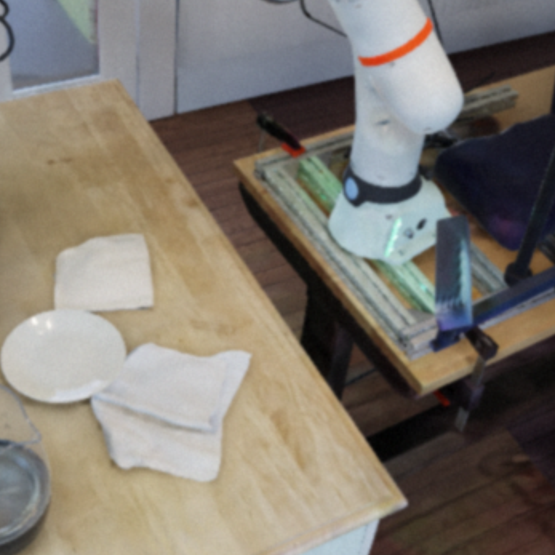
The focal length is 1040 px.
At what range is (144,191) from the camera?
70.16 inches

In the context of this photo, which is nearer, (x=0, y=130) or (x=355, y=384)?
(x=0, y=130)

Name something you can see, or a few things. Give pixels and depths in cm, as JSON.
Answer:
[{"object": "white napkin", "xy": [115, 283], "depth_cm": 161.3}, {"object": "white cloth", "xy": [159, 389], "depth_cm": 147.1}, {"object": "white plate", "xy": [47, 370], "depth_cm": 149.2}, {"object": "glass kettle", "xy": [2, 487], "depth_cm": 118.6}]

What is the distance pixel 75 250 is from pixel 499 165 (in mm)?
778

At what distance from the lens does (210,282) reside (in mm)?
1646

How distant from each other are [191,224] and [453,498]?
3.663ft

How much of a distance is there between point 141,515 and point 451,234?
538 mm

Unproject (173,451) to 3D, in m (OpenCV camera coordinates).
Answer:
(-0.139, 0.233, 1.407)

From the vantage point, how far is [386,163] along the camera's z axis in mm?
1621

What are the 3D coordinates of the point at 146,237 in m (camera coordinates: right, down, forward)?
(-0.211, -0.065, 1.703)

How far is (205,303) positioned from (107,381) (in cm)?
21.7

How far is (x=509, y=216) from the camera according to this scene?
1806 millimetres

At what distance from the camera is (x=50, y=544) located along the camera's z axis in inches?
51.42

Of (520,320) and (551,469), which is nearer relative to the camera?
(520,320)

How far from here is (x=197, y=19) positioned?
10.620 ft

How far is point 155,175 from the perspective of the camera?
71.41 inches

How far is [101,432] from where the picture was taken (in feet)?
4.689

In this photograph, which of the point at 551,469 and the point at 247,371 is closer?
the point at 247,371
